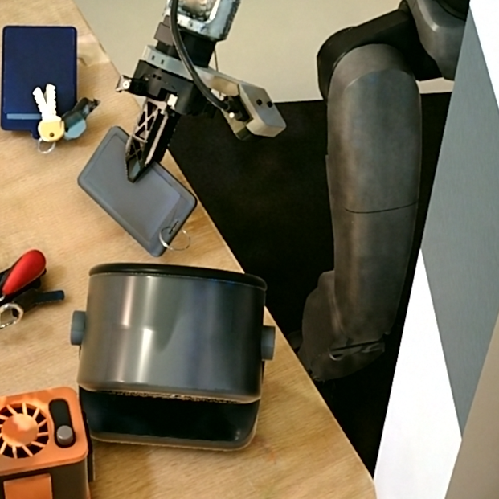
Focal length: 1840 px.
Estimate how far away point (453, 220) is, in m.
1.148
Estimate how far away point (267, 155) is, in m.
2.680
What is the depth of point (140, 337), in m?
1.418
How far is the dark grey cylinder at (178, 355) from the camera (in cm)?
144.9
